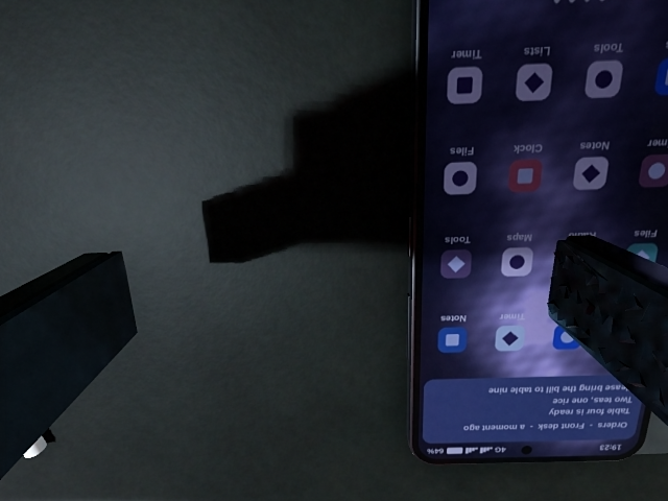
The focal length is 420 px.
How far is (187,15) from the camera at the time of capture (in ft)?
0.36

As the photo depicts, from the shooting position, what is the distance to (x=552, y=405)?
0.13 metres

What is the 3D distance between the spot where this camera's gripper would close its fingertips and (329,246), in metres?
0.03

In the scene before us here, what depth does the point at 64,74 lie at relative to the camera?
0.11 metres

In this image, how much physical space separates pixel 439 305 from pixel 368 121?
56mm

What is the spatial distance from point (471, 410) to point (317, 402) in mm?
50

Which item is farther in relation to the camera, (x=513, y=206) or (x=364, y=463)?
(x=364, y=463)

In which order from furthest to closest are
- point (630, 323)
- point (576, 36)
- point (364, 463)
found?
point (364, 463) → point (576, 36) → point (630, 323)

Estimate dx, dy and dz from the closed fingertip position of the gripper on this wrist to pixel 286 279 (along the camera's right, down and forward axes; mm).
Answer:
(-15, 1, 35)

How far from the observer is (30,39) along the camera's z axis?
11.2 cm

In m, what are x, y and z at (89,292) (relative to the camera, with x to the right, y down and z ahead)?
(-0.047, 0.008, 0.081)

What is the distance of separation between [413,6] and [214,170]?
0.07 meters

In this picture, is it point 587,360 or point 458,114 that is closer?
point 458,114

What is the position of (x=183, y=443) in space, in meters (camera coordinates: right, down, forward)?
(-0.053, 0.068, 0.150)

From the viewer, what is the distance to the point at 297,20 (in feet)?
0.36

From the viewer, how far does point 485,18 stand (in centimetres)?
10.1

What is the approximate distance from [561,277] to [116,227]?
12.0 centimetres

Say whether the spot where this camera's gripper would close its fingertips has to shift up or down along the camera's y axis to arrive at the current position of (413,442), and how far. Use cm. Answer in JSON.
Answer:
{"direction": "down", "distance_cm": 5.4}

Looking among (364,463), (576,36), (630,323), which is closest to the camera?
(630,323)

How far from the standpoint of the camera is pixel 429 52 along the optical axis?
0.10 m

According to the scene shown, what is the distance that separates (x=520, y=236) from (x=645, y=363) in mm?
55

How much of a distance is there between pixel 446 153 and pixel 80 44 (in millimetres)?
100

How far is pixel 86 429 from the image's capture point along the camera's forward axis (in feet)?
0.49

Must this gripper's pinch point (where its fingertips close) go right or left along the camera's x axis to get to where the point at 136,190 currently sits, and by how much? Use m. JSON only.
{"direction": "left", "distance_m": 0.058}

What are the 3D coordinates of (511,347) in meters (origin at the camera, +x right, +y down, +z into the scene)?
(0.053, 0.029, 0.127)

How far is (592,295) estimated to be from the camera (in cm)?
8.0

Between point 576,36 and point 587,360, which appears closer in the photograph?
point 576,36
